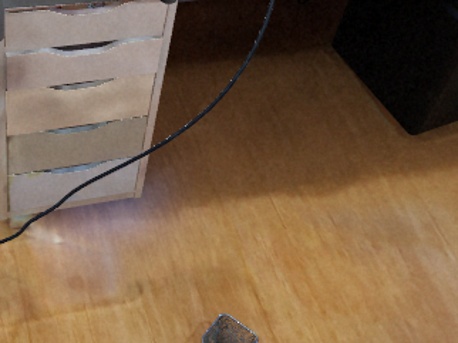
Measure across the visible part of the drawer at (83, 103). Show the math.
True size ~ 32.1 cm
Opposite edges: (5, 113), (150, 96)
Apparent size = sqrt((150 - 5)**2 + (113 - 96)**2) = 146 px
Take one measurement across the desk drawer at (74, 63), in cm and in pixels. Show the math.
True size ~ 32.3 cm
Opposite edges: (5, 72), (160, 54)
Apparent size = sqrt((160 - 5)**2 + (72 - 54)**2) = 156 px
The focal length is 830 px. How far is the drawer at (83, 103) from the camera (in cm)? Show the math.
Depth = focal length * true size / apparent size = 830 * 32.1 / 146 = 182.5 cm
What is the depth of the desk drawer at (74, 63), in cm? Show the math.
Depth = focal length * true size / apparent size = 830 * 32.3 / 156 = 171.9 cm
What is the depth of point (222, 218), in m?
2.132
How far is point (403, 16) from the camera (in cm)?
227.9
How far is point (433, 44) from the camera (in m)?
2.205
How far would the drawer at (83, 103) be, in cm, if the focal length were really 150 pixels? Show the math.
Depth = focal length * true size / apparent size = 150 * 32.1 / 146 = 33.0 cm
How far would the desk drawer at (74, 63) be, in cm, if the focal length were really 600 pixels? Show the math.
Depth = focal length * true size / apparent size = 600 * 32.3 / 156 = 124.2 cm
